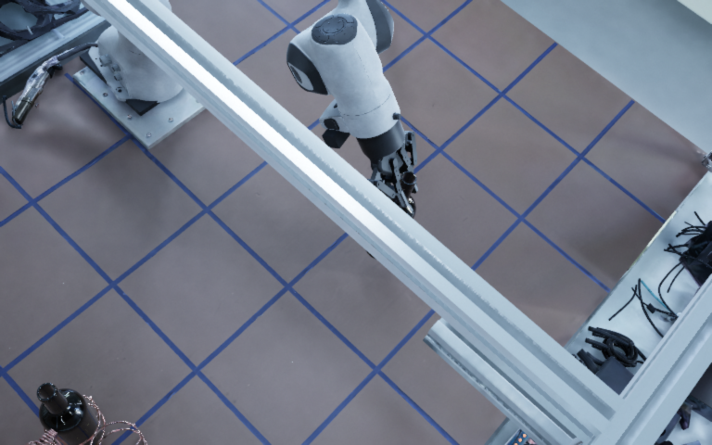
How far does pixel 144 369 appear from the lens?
1.405 metres

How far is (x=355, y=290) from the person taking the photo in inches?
60.53

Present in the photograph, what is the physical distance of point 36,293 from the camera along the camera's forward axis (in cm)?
144.3

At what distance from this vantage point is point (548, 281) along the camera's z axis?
160.9 centimetres

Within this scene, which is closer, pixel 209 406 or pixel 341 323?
pixel 209 406

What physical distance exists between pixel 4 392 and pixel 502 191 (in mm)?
1077

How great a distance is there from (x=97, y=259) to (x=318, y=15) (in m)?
0.803

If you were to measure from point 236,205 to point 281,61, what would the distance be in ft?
1.306

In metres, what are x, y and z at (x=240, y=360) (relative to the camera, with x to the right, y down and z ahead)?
(-0.218, 0.260, 1.438)

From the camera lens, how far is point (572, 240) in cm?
166.5

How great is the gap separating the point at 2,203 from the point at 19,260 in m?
0.135

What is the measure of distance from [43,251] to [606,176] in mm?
1230

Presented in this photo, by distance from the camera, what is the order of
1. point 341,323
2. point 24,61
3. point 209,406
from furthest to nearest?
point 24,61, point 341,323, point 209,406

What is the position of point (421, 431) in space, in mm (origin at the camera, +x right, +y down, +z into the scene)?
(122, 390, 1423)

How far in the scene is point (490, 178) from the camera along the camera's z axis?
1711 millimetres

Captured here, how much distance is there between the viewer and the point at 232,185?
1610mm

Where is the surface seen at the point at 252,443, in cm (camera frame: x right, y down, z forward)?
(-18.6, 39.8, 137.0)

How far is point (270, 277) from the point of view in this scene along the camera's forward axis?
1525 mm

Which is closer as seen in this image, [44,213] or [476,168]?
[44,213]

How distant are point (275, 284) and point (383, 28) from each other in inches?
22.72

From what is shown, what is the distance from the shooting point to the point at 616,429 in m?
0.490

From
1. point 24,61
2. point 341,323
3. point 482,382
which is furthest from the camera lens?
point 24,61

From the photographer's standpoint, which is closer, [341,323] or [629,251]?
[341,323]
